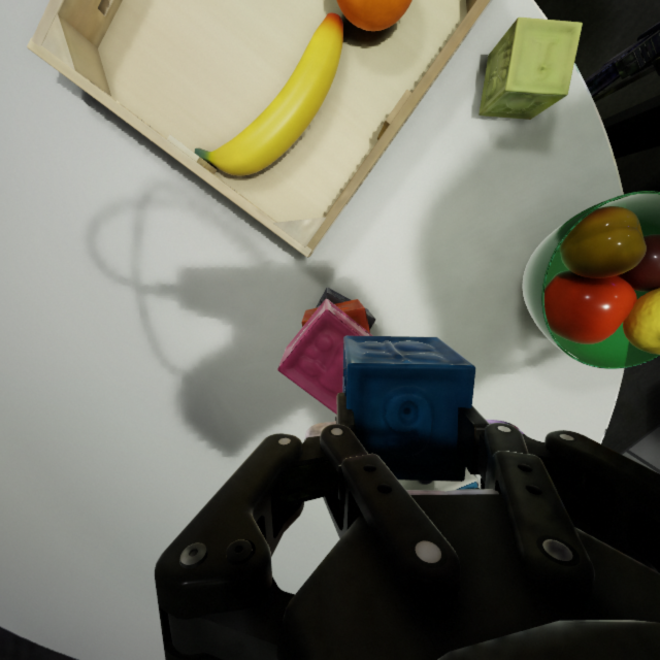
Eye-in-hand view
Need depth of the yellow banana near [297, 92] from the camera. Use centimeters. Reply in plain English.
The yellow banana near [297, 92] sits 28.9 cm from the camera.

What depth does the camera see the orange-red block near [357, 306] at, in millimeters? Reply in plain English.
The distance between the lens and the orange-red block near [357, 306] is 284 mm.

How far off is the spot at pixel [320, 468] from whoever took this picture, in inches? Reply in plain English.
The distance between the lens and the spot at pixel [320, 468] is 4.5 in.

